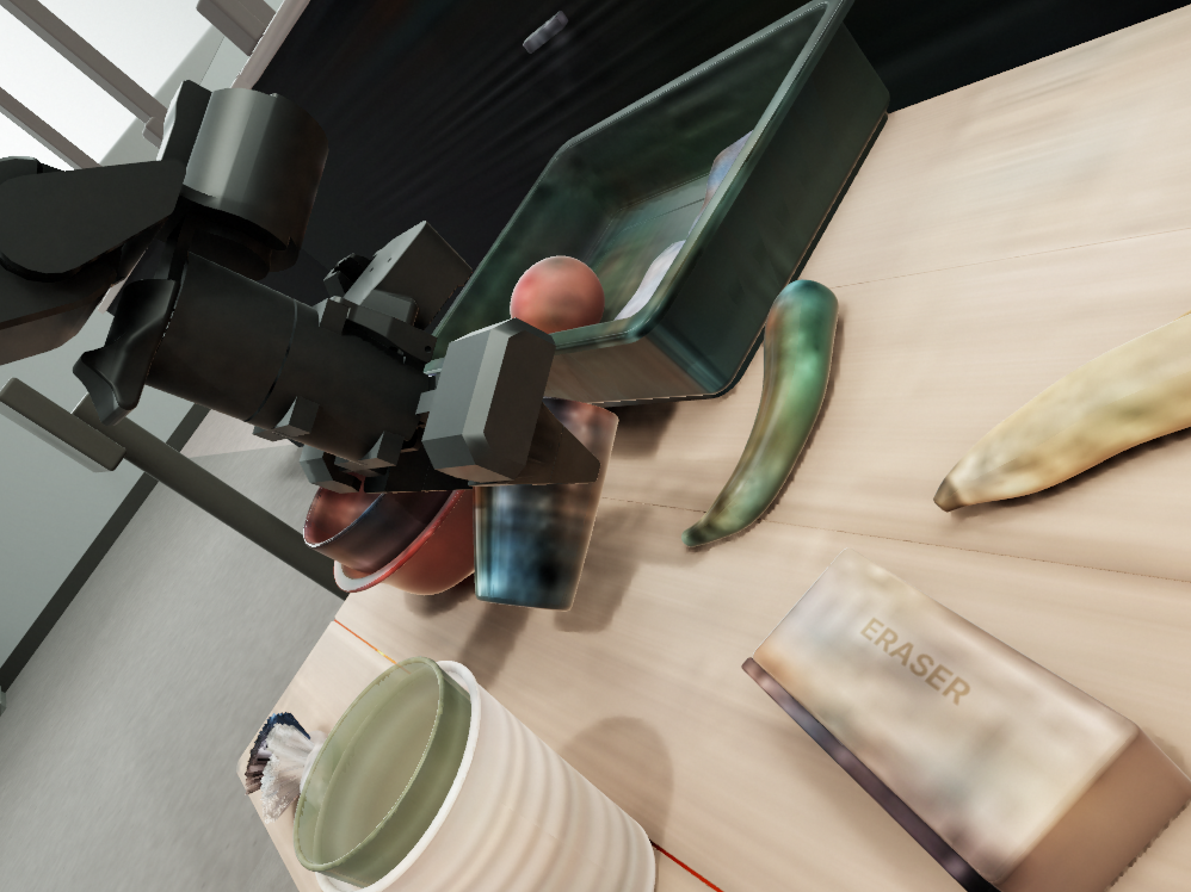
Of the curved green vegetable and the white brush near (x=292, y=745), the more remote from the camera is the white brush.
From the image, the width of the block eraser is estimated at 2.3 in.
The image puts the block eraser at a depth of 8.9 in.
